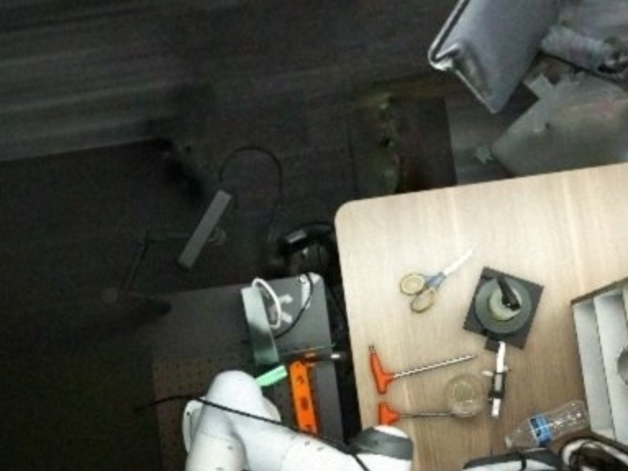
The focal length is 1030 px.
The camera sees the clear plastic cup at pixel (469, 389) at a depth of 2.38 m.
The Euclidean distance from point (615, 181) to the clear plastic cup at pixel (469, 389) measures 0.60 m.
The z-distance from the camera to the water bottle at pixel (545, 427) is 2.29 m.
The distance between the lens and the orange spirit level at pixel (305, 397) is 2.35 m.
Looking through the camera, the yellow handled scissors at pixel (433, 283) is about 2.40 m away.
The camera sees point (600, 370) at a depth of 2.34 m.
Point (59, 452) lies at roughly 2.34 m from the camera.
